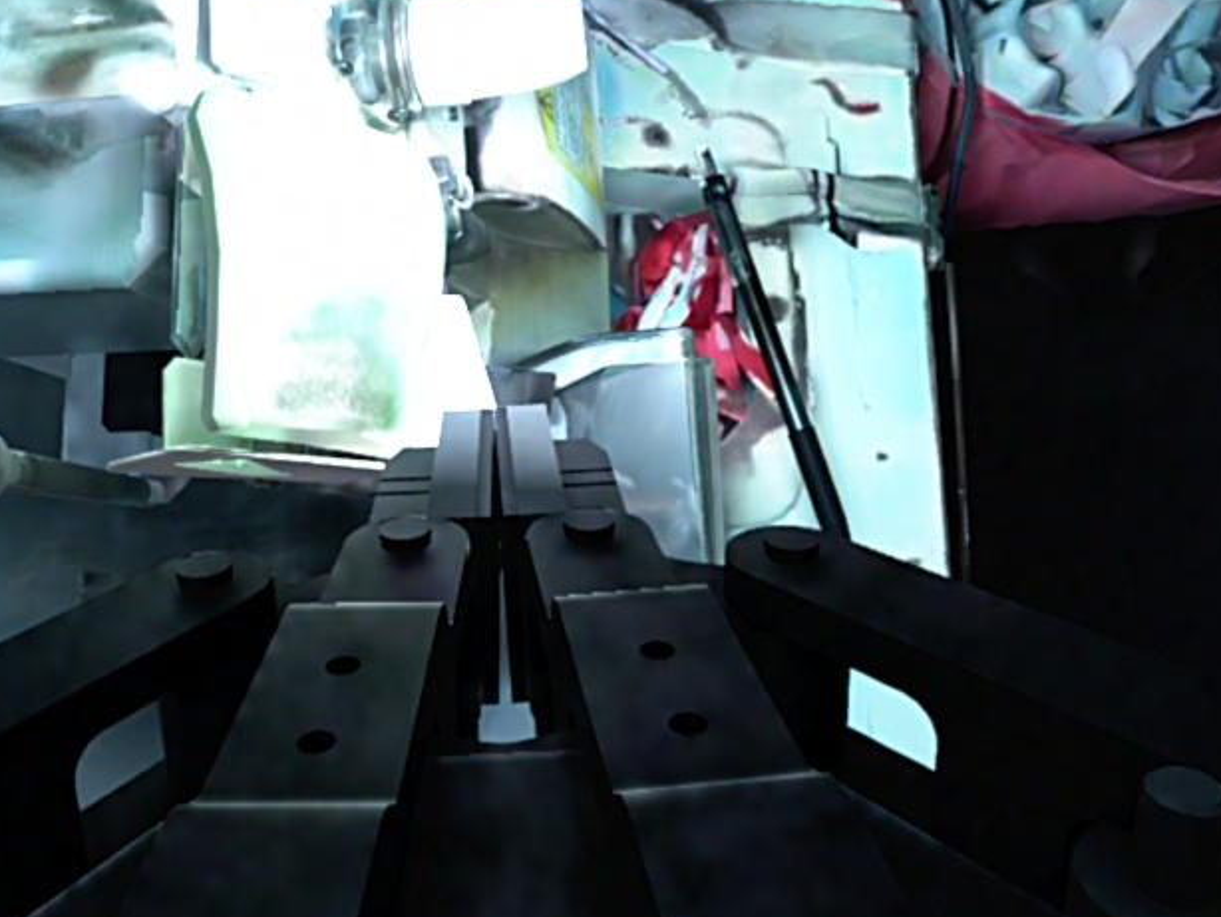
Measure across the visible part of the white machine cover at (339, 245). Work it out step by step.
Actual size ≈ 5.6 cm
Opposite edges: (334, 117), (349, 451)
Size in pixels = √((349 − 334)² + (451 − 117)²) = 334 px
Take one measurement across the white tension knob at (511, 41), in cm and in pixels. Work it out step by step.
Actual size ≈ 3.2 cm
Opposite edges: (410, 52), (584, 34)
Size in pixels = √((584 − 410)² + (52 − 34)²) = 175 px
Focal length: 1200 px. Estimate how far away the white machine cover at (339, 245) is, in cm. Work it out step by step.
Distance = focal length × actual size ÷ size in pixels = 1200 × 5.6 ÷ 334 = 20.1 cm
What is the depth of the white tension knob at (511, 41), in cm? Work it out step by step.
Distance = focal length × actual size ÷ size in pixels = 1200 × 3.2 ÷ 175 = 21.9 cm
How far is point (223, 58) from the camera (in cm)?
20.9
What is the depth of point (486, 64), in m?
0.218
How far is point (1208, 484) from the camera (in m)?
0.527
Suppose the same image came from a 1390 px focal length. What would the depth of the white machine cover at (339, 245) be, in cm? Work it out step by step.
Distance = focal length × actual size ÷ size in pixels = 1390 × 5.6 ÷ 334 = 23.3 cm
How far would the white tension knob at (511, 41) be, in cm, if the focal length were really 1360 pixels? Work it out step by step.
Distance = focal length × actual size ÷ size in pixels = 1360 × 3.2 ÷ 175 = 24.9 cm
